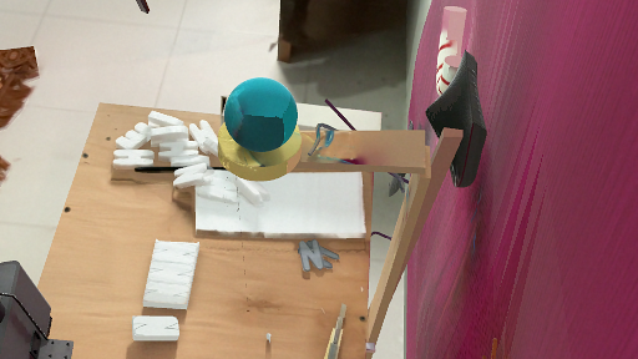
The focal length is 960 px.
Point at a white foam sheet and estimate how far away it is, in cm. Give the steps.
Location: (328, 216)
Edge pixels: (195, 203), (363, 206)
Size in pixels = √((363 - 195)² + (206 - 203)²) = 168 px
Physical size ≈ 26.6 cm
Depth = focal length × physical size / size in pixels = 960 × 26.6 / 168 = 152.0 cm
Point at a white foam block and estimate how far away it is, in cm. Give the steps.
Location: (166, 271)
Edge pixels: (149, 269), (192, 278)
Size in pixels = √((192 - 149)² + (278 - 269)²) = 44 px
Physical size ≈ 6.6 cm
Depth = focal length × physical size / size in pixels = 960 × 6.6 / 44 = 144.0 cm
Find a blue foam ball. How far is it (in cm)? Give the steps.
Location: (252, 102)
Edge pixels: (261, 77), (261, 151)
Size in pixels = 151 - 77 = 74 px
Physical size ≈ 8.3 cm
Depth = focal length × physical size / size in pixels = 960 × 8.3 / 74 = 107.7 cm
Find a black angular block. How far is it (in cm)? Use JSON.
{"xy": [456, 99], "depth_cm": 126.3}
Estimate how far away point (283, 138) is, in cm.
107.0
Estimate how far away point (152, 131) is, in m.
1.588
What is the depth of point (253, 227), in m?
1.481
